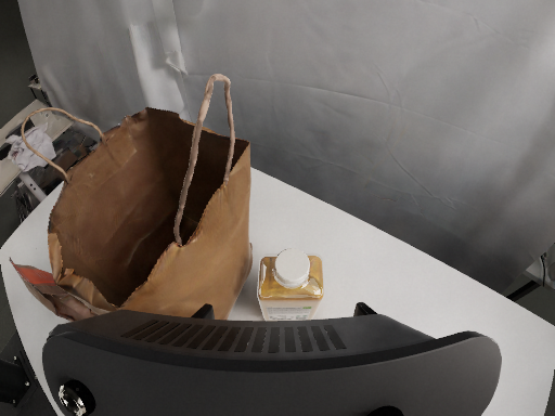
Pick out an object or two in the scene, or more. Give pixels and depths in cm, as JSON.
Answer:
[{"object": "brown paper bag", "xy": [146, 231], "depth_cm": 37.1}]

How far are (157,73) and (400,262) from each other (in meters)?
0.94

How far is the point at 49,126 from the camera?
931 millimetres

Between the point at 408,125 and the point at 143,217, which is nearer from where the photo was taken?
the point at 143,217

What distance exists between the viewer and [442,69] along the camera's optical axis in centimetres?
35.2

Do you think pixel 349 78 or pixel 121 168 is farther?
pixel 349 78

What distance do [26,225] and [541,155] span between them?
4.207 feet

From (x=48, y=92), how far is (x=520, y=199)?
1.88m

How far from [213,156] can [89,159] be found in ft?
0.48

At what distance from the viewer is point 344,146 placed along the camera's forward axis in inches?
24.90

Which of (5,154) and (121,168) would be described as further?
(5,154)

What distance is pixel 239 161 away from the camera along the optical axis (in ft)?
0.71

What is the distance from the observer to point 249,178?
25.7 centimetres

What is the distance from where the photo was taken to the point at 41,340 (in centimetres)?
30.3

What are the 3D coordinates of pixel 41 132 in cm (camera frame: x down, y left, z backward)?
(-35.5, 111.0, -77.9)

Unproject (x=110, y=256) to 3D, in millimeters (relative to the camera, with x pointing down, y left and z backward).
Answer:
(66, 228, -287)

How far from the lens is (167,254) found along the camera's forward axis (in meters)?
0.16

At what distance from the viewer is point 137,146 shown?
0.30m
